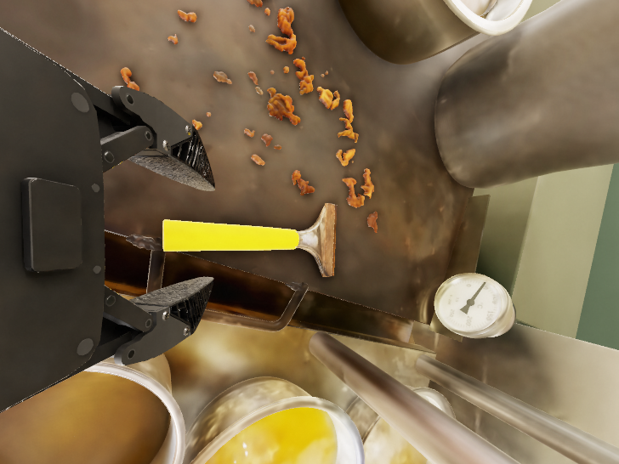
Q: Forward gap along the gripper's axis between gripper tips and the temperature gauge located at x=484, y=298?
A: 154 millimeters or so.
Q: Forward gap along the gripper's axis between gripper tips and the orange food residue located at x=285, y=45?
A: 88 millimeters or so.
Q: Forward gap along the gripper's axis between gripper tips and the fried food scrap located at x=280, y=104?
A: 85 millimeters or so.
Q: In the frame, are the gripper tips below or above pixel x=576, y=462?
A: The gripper tips appear above pixel x=576, y=462 in the frame.
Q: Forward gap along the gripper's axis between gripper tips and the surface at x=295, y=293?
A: 110 millimeters or so.
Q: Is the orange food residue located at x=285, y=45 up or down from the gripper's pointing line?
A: The gripper should go up.
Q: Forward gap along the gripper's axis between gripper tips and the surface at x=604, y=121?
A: 117 millimeters or so.
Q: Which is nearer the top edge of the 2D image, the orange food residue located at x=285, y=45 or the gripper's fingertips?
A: The orange food residue located at x=285, y=45 is closer to the top edge than the gripper's fingertips.
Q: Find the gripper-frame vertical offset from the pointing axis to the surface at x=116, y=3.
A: Go 204 millimeters up.
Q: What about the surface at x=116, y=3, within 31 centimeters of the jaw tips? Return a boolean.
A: True
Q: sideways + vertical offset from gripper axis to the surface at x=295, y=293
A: Move the gripper 58 millimeters right and 76 millimeters down.
